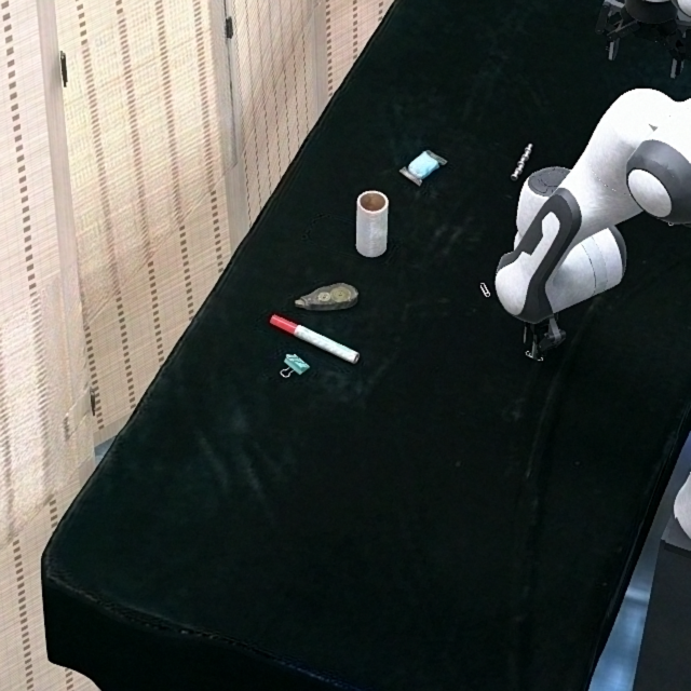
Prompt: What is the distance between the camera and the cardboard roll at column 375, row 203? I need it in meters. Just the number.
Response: 3.68

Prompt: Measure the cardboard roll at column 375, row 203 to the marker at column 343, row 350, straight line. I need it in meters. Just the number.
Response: 0.25

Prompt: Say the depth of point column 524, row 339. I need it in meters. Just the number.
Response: 3.58

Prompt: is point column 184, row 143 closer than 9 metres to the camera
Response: yes

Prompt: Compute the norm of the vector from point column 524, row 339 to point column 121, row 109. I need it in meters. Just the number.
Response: 0.77

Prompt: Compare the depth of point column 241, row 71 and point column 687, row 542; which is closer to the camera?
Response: point column 687, row 542

